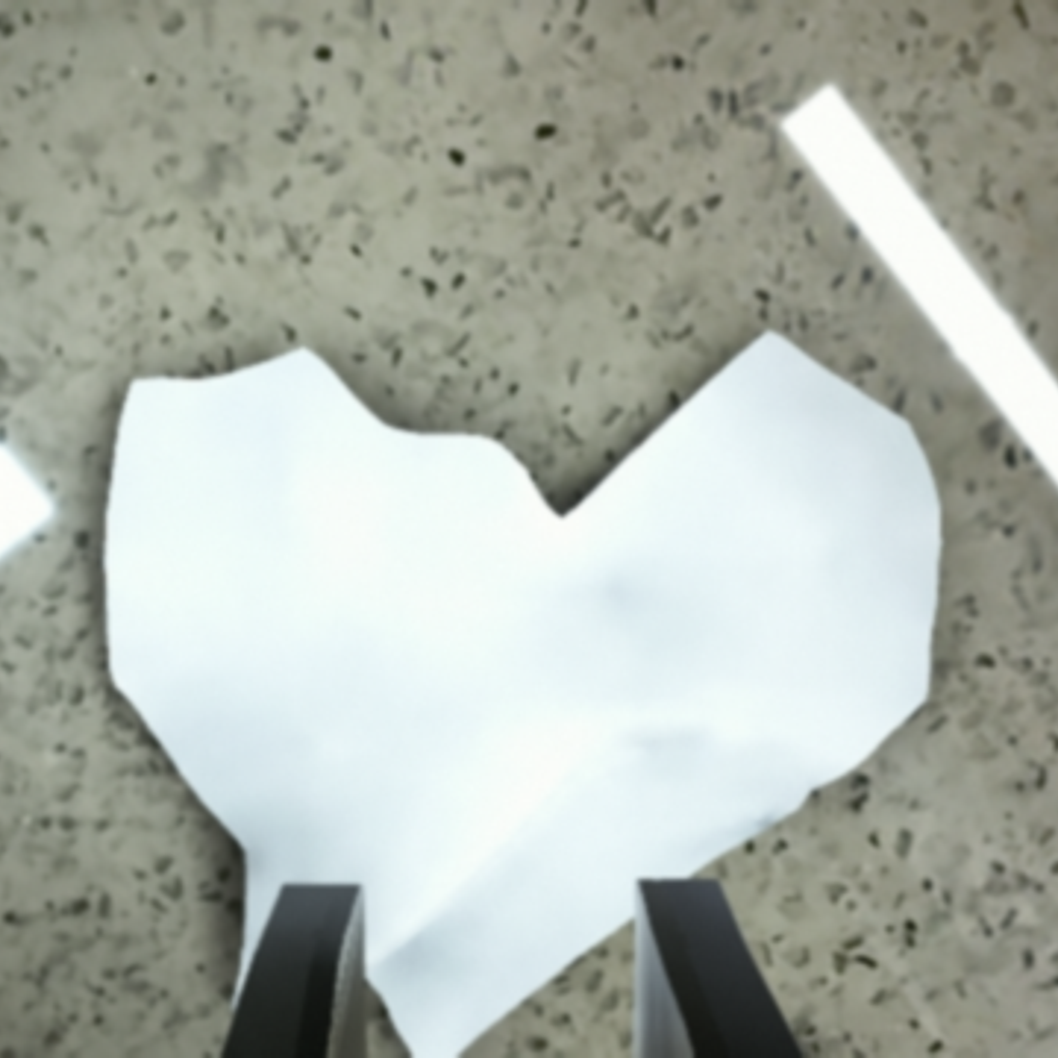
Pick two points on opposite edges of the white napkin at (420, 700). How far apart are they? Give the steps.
Real span ≈ 12.5 cm
Endpoints: (138, 711), (928, 681)
Span in the image = √((928 - 138)² + (711 - 681)²) = 791 px
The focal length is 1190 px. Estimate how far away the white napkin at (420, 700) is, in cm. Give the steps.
Distance from the camera = focal length × real span / span in the image = 1190 × 12.5 / 791 = 18.8 cm
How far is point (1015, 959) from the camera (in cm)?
20.3
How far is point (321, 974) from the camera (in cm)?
8.7
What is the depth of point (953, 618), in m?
0.198
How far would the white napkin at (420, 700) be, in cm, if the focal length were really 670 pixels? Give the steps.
Distance from the camera = focal length × real span / span in the image = 670 × 12.5 / 791 = 10.6 cm
